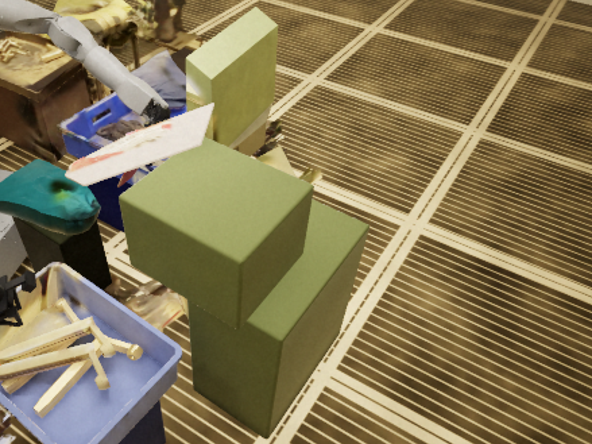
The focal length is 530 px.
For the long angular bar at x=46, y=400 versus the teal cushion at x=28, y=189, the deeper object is the teal cushion.
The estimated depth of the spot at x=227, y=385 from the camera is 1.6 m.
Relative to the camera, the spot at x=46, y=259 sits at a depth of 1.8 m.
